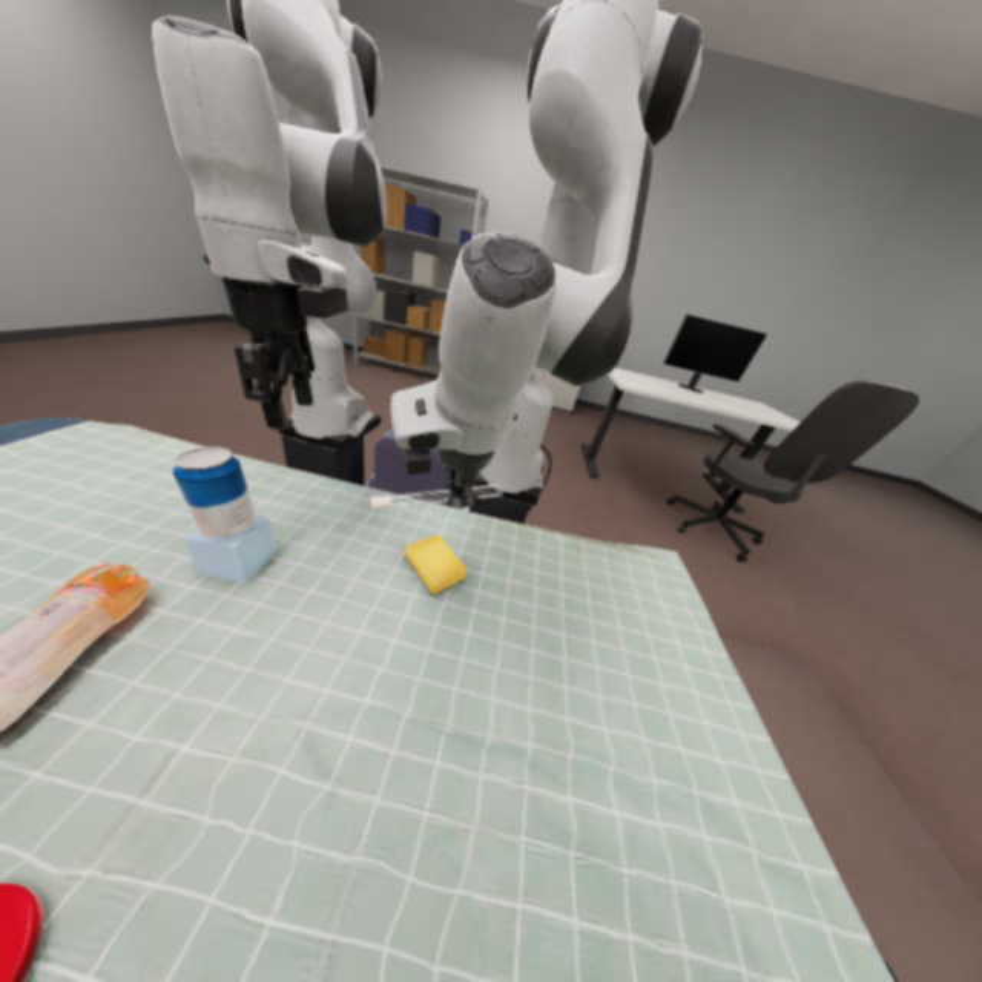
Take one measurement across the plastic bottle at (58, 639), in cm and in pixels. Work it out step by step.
Real size ≈ 6.0 cm
Edges: (33, 612), (76, 658)
Size in pixels = √((76 - 33)² + (658 - 612)²) = 63 px
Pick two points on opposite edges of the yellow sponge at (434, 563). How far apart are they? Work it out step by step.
Real size ≈ 6.8 cm
Edges: (418, 575), (452, 551)
Size in pixels = √((452 - 418)² + (575 - 551)²) = 42 px
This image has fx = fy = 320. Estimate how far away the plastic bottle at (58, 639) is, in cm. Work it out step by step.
Distance from the camera = focal length × real size / size in pixels = 320 × 6.0 / 63 = 30.5 cm
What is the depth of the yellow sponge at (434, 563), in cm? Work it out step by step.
Distance from the camera = focal length × real size / size in pixels = 320 × 6.8 / 42 = 51.8 cm
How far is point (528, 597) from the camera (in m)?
0.540
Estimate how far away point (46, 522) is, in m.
0.475
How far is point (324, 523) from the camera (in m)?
0.583
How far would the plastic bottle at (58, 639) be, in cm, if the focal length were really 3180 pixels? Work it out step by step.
Distance from the camera = focal length × real size / size in pixels = 3180 × 6.0 / 63 = 302.9 cm
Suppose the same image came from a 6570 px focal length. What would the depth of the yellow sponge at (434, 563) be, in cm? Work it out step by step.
Distance from the camera = focal length × real size / size in pixels = 6570 × 6.8 / 42 = 1063.7 cm
